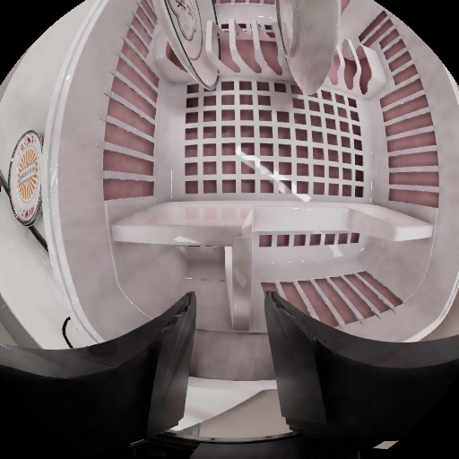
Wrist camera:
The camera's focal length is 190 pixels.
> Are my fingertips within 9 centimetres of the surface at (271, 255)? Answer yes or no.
no
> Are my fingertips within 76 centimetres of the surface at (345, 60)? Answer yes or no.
yes
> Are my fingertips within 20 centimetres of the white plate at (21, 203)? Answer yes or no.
no
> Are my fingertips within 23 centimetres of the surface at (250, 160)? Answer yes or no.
yes
